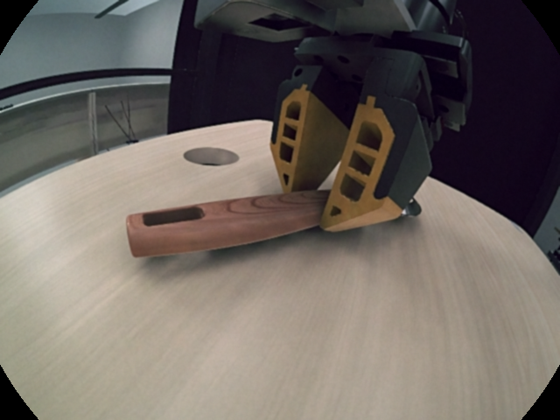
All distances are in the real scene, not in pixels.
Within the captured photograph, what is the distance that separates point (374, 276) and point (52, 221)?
16.8 cm

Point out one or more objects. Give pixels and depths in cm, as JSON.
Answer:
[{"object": "wooden handled utensil", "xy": [239, 213], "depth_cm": 8.2}]

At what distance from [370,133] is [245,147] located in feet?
0.53

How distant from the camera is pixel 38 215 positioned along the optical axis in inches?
2.80

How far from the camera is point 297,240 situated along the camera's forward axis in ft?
0.35

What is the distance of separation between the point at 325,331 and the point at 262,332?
0.071ft

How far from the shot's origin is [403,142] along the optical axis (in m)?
0.07

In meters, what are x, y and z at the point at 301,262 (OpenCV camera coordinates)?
(0.009, 0.023, 0.094)

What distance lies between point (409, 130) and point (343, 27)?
0.219 ft

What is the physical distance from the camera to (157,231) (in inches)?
2.46

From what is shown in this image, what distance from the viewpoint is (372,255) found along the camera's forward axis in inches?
4.21

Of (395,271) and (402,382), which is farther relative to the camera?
(395,271)

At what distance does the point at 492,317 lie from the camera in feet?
0.24

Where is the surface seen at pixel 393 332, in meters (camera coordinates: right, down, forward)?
(0.043, 0.047, 0.068)

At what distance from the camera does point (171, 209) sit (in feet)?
0.24

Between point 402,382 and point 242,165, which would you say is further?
point 242,165

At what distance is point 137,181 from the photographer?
4.88 inches

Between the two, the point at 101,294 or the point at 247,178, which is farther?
the point at 247,178
